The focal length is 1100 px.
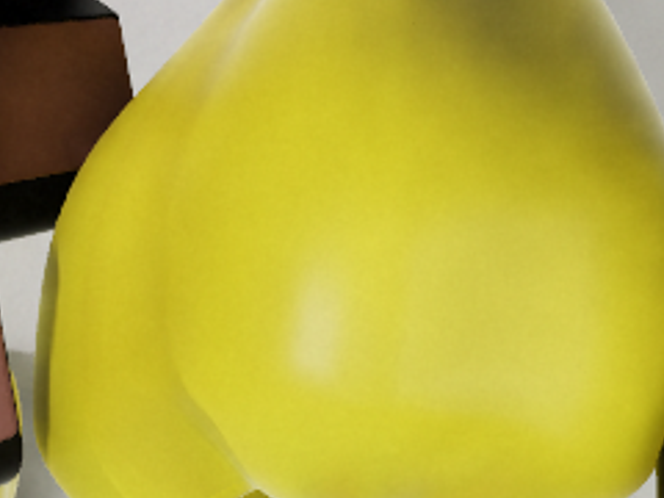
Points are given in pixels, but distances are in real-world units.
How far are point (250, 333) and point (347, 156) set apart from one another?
1.9cm

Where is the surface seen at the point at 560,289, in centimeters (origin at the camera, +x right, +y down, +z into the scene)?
(2.2, 0.4, 10.7)

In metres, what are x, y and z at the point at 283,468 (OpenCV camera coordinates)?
(-0.004, 0.021, 0.107)

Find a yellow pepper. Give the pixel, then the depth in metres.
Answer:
(239, 280), 0.105 metres

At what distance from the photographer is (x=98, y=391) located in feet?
0.389

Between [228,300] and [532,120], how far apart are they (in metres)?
0.036

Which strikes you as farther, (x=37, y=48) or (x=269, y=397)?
(x=37, y=48)

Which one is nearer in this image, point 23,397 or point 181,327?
point 181,327

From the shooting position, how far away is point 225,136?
0.371 ft

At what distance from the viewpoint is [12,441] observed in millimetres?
121

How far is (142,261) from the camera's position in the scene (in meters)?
0.118

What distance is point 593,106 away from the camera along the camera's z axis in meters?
0.117

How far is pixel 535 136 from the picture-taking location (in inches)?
4.38

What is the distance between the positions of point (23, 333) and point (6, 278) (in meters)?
0.015

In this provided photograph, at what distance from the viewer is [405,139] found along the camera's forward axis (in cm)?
10.6

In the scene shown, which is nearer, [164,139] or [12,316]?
[164,139]

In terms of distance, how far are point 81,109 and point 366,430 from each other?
0.064 m

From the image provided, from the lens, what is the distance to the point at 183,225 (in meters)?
0.113
